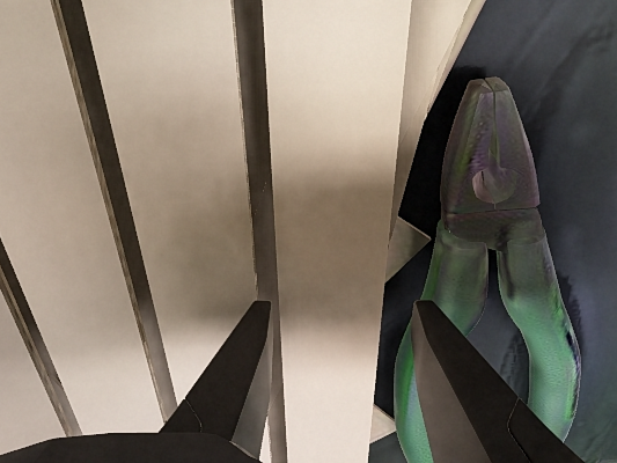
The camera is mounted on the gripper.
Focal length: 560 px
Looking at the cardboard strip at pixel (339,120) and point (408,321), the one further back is point (408,321).
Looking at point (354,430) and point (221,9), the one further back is point (354,430).
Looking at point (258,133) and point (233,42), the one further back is point (258,133).
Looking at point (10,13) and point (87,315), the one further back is point (87,315).
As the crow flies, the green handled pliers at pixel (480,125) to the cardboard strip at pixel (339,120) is 3.2 centimeters.
